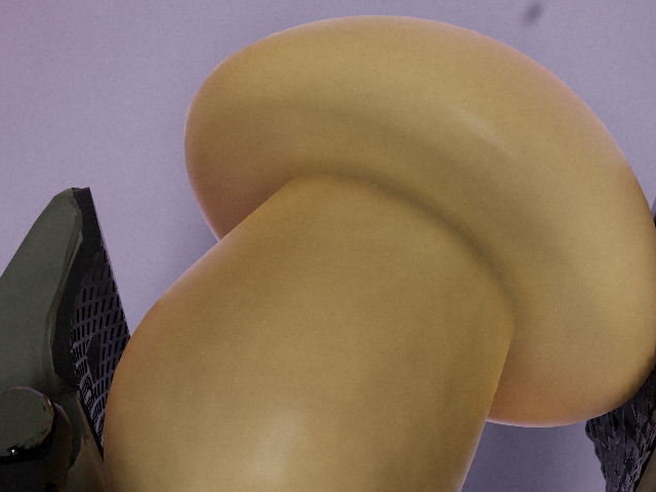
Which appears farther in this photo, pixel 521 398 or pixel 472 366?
pixel 521 398

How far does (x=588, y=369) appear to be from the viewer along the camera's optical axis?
0.341 ft

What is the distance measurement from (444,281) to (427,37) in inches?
1.03

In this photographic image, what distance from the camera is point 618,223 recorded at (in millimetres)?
89

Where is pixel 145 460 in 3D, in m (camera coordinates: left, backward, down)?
(0.018, -0.087, 0.021)

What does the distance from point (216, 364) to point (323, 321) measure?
0.45 inches

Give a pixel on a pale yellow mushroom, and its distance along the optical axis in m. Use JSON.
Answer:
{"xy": [429, 287], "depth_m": 0.094}

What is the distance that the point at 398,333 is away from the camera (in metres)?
0.09

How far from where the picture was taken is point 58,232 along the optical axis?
0.375 ft

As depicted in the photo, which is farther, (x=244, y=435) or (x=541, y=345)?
(x=541, y=345)

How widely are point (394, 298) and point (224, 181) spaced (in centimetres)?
3.7

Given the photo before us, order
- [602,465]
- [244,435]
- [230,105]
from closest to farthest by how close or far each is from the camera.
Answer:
[244,435]
[230,105]
[602,465]

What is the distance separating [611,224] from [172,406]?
0.155 feet

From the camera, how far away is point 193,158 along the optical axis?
11.8cm

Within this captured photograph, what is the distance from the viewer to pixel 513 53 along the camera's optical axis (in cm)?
9.8

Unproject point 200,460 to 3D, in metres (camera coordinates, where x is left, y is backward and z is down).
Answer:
(0.012, -0.083, 0.021)

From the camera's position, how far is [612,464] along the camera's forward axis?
12.8 cm

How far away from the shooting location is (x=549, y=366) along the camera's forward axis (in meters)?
0.11
